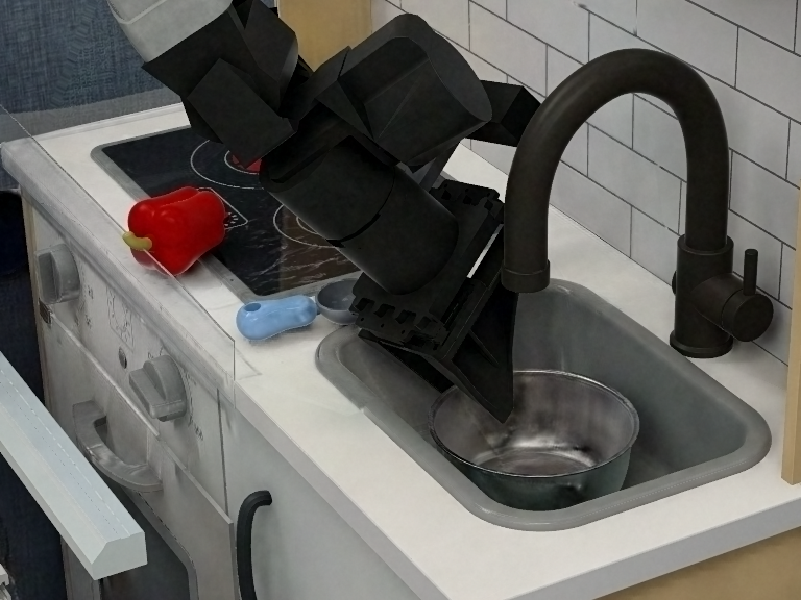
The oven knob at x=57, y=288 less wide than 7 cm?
yes
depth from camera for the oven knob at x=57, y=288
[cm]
149
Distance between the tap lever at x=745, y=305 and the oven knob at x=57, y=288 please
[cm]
51
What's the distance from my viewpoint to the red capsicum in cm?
133
